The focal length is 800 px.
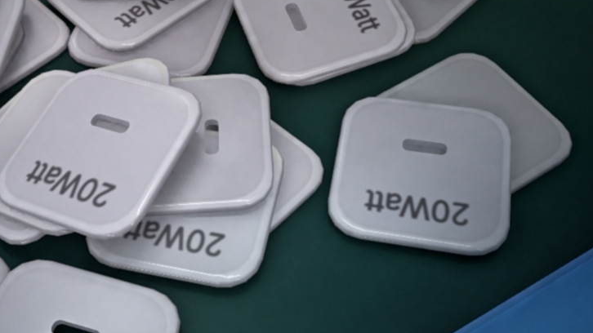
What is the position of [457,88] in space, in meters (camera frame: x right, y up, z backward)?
(0.032, 0.016, -0.162)

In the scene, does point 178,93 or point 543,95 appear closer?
point 178,93

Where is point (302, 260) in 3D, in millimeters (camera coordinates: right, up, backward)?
(1, -17, -142)

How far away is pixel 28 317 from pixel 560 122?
0.104 m

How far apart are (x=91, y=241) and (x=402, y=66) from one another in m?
0.073

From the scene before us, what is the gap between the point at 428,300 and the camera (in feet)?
0.452

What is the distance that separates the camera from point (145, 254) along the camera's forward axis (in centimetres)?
13.7

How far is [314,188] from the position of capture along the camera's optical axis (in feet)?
0.486

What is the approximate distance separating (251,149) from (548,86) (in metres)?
0.063

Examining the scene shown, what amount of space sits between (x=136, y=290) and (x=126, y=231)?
1.2 cm

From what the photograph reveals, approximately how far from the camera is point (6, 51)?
0.157m

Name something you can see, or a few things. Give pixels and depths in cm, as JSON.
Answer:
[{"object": "white face plate", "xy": [118, 24], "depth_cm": 16.8}]

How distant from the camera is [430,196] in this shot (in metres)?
0.145

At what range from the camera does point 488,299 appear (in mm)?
138

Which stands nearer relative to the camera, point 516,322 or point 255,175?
point 516,322

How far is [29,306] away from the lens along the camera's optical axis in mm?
130

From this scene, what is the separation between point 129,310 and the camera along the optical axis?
5.17 inches

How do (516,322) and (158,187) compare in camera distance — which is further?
(158,187)
